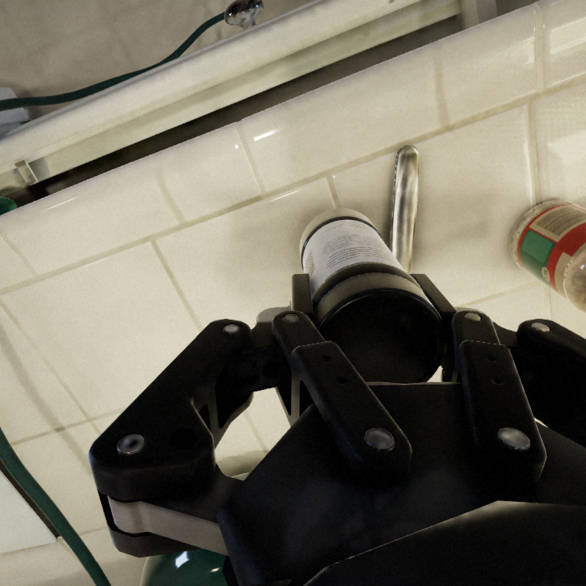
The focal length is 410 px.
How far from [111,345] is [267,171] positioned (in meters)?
0.157

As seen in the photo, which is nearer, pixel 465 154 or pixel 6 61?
pixel 465 154

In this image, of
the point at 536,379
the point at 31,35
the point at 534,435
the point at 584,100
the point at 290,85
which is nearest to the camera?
the point at 534,435

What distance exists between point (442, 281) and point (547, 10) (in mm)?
146

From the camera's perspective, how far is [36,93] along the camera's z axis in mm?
1024

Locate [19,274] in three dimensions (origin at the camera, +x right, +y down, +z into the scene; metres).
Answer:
(-0.168, -0.011, 0.251)

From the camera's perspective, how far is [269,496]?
7.3 cm

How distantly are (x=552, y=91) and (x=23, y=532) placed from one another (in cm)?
49.3

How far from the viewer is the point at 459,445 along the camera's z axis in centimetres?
8.3

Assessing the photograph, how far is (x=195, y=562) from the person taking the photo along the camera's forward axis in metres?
0.261

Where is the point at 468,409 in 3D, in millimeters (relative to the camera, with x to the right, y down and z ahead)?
(39, 26, 90)

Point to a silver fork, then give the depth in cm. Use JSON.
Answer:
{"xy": [410, 178], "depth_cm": 22.6}

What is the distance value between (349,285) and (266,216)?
0.120m

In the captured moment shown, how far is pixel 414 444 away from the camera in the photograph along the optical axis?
83 mm

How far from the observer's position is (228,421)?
0.119m

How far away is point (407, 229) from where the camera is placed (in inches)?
9.28

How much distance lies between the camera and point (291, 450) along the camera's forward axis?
0.083m

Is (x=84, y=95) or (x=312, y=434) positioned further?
(x=84, y=95)
